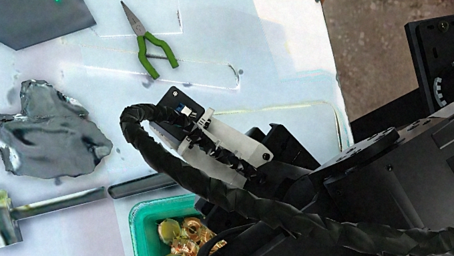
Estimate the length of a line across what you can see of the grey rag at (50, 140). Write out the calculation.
Physical size ≈ 12.3 cm
Endpoints: (4, 113), (95, 167)
Size in pixels = √((95 - 4)² + (167 - 113)²) = 106 px
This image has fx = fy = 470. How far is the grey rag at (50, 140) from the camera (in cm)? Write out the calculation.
Depth = focal length · physical size / size in pixels = 470 · 12.3 / 106 = 54.5 cm
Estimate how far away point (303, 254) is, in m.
0.252
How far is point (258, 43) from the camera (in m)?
0.608
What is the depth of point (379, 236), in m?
0.133
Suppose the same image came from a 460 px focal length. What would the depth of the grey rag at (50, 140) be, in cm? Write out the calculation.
Depth = focal length · physical size / size in pixels = 460 · 12.3 / 106 = 53.4 cm
